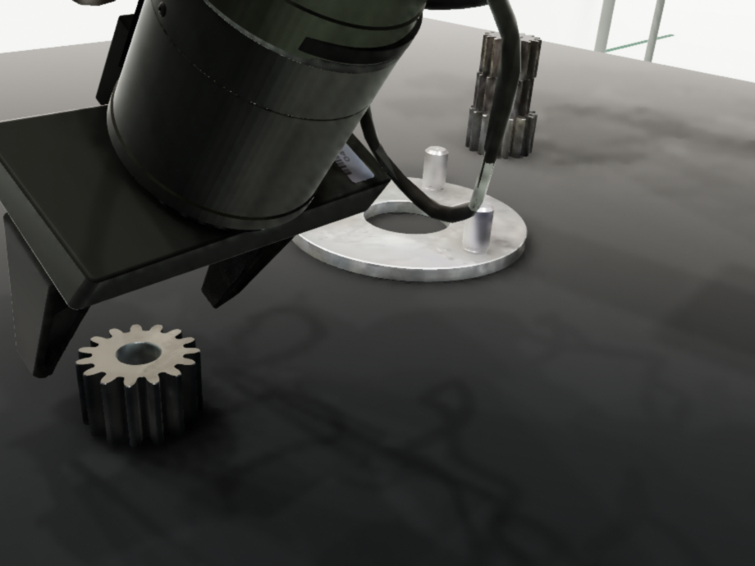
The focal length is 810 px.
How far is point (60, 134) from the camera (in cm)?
20.0
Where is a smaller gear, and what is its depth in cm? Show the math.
Position in the image: (166, 368)
Edge pixels: (79, 393), (201, 377)
Span in the image = sqrt((201 - 79)^2 + (393 - 377)^2) = 123 px
Actual span ≈ 4.2 cm
Distance = focal length * actual span / span in the image = 810 * 4.2 / 123 = 27.7 cm
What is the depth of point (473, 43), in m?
1.008
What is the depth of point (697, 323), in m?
0.392
